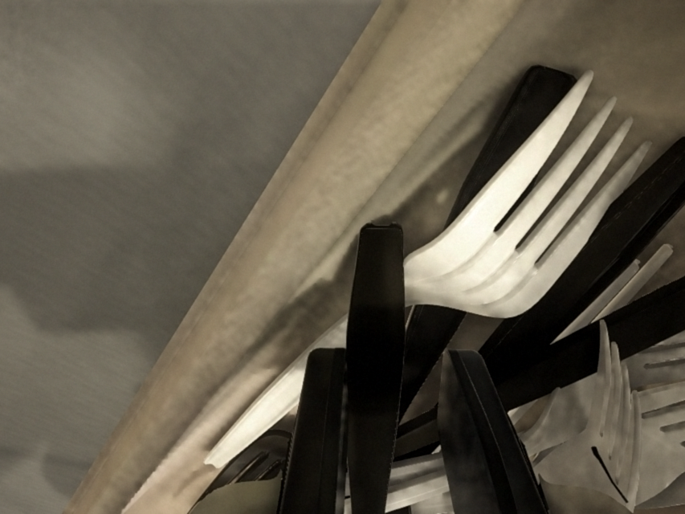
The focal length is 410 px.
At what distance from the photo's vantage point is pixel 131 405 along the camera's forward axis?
0.183 ft

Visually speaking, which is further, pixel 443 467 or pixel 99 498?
pixel 443 467

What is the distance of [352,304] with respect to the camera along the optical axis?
0.272ft

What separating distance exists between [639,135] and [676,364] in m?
0.06

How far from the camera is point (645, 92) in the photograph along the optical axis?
2.44 inches

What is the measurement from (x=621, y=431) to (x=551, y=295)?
1.13 inches

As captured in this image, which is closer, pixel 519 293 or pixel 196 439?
pixel 519 293

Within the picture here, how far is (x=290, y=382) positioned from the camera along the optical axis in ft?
0.38

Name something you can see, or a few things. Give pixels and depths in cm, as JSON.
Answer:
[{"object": "white plastic fork", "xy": [482, 277], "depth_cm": 7.2}]

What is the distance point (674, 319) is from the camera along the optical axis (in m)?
0.08

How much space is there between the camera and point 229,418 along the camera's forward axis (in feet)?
0.42

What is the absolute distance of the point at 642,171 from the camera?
3.06 inches

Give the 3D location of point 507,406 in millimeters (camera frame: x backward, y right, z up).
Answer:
(-97, 40, -36)

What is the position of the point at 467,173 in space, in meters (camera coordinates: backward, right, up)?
(-0.081, 0.025, 0.017)

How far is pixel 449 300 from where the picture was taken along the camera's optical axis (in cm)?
8.5

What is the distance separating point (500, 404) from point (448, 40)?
0.06 meters

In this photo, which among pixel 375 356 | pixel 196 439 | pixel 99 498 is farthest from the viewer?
pixel 196 439
